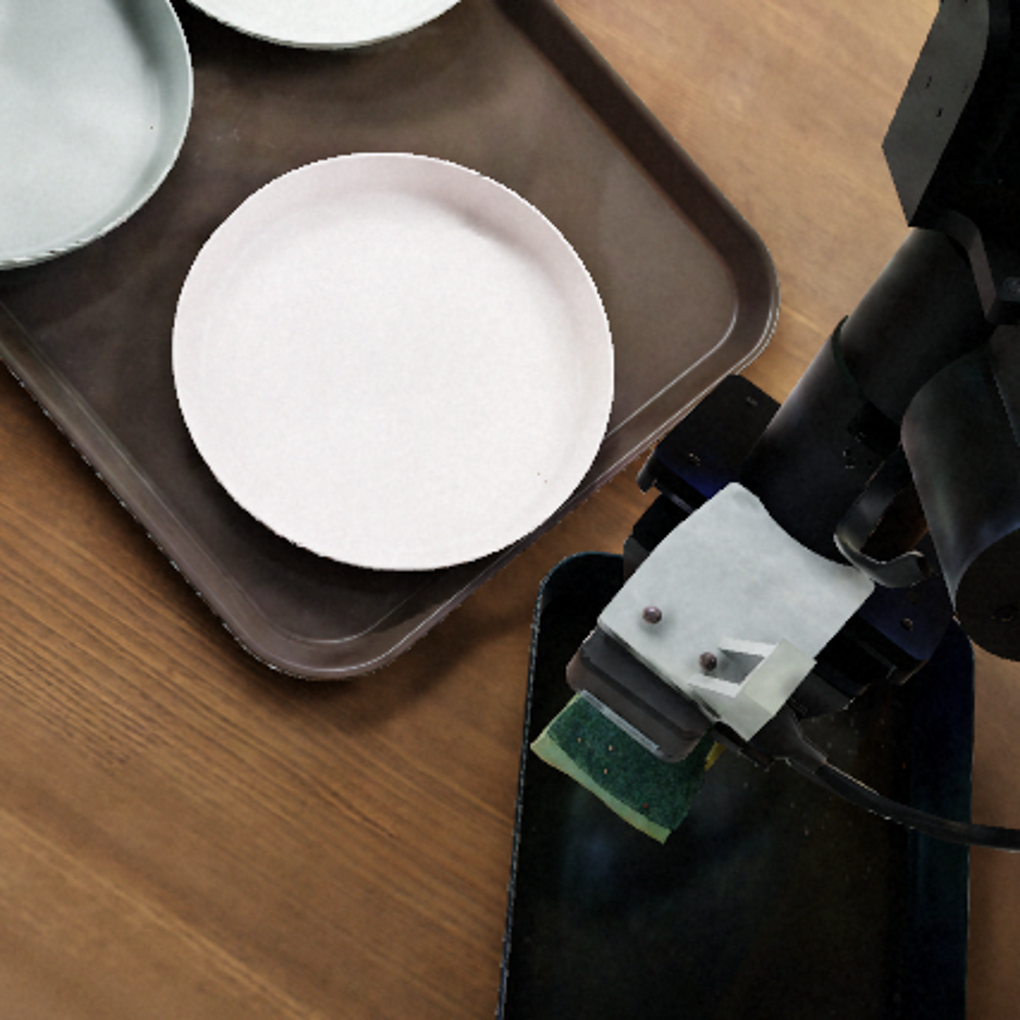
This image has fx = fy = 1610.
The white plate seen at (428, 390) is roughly seven inches across.
